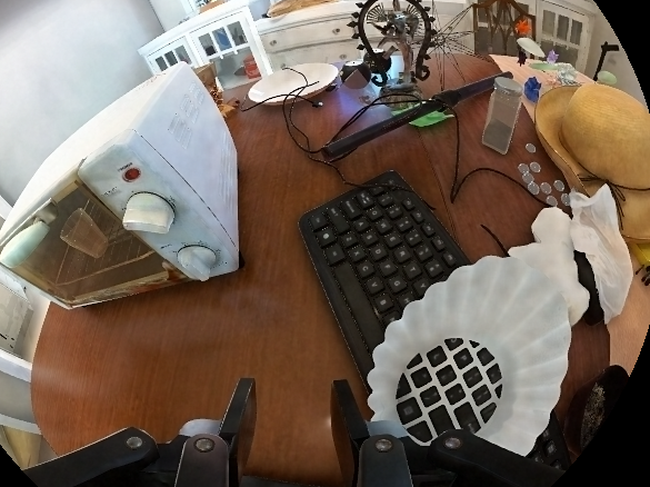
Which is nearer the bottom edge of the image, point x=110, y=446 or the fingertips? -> Point x=110, y=446.
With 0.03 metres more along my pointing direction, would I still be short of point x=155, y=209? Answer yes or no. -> Yes.
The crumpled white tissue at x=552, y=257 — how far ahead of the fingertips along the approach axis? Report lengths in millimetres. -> Around 71 millimetres.
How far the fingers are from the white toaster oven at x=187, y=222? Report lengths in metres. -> Around 0.161 metres.
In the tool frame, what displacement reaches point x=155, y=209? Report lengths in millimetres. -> 107 millimetres left; 87 millimetres up; 83 millimetres forward.
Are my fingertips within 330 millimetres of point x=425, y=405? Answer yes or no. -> Yes.
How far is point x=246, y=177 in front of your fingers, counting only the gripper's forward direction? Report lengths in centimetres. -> Around 30.4 centimetres.
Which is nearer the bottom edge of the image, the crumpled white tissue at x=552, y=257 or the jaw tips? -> The jaw tips.
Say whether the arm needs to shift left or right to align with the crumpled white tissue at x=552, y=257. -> Right.
